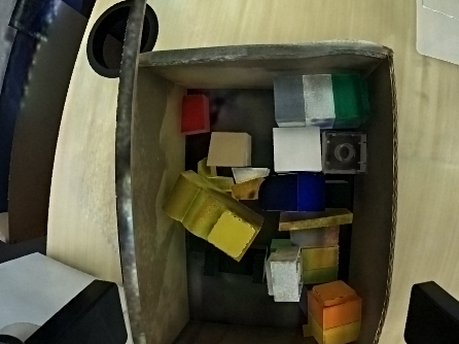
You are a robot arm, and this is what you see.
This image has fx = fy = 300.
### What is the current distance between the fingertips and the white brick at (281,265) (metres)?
Around 0.112 meters to the white brick at (281,265).

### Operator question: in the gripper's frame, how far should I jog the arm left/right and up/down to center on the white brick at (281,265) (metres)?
Go 0.013 meters right and 0.029 meters down.

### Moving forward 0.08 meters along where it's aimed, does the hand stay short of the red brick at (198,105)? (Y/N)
Y.

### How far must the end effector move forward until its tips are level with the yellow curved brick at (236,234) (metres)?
0.116 meters in the pointing direction.

